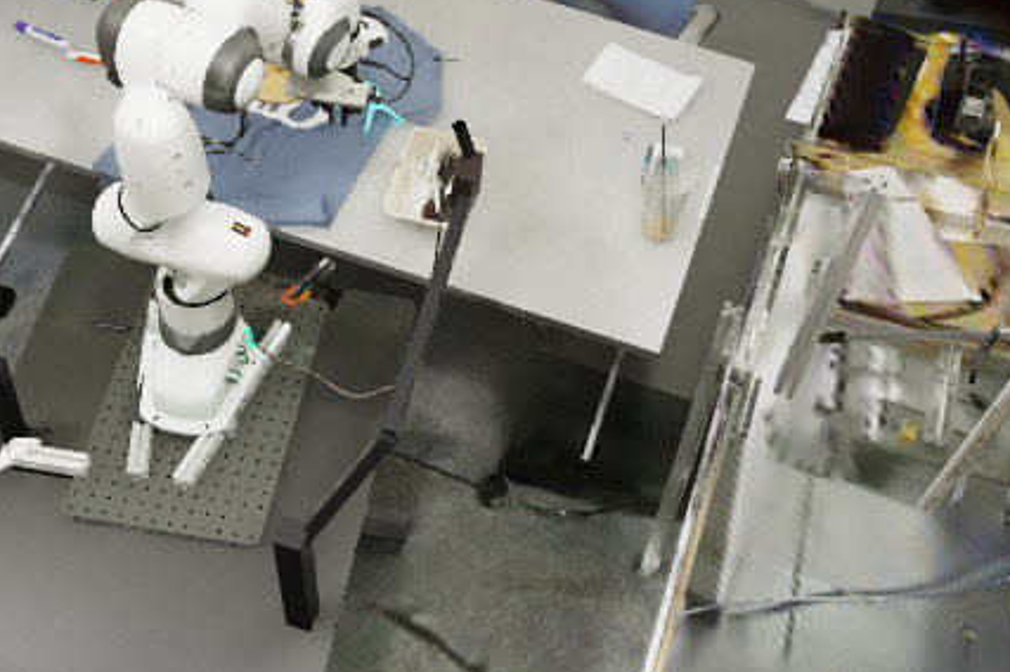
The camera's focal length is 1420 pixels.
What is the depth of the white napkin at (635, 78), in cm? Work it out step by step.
Physical span ≈ 21.2 cm
Edges: (596, 60), (687, 102)
Span in the image = √((687 − 596)² + (102 − 60)²) = 100 px
Depth = focal length × physical span ÷ span in the image = 1420 × 21.2 ÷ 100 = 301.0 cm
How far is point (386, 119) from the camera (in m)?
2.772
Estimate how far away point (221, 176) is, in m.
2.651
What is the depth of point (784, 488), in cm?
244.0
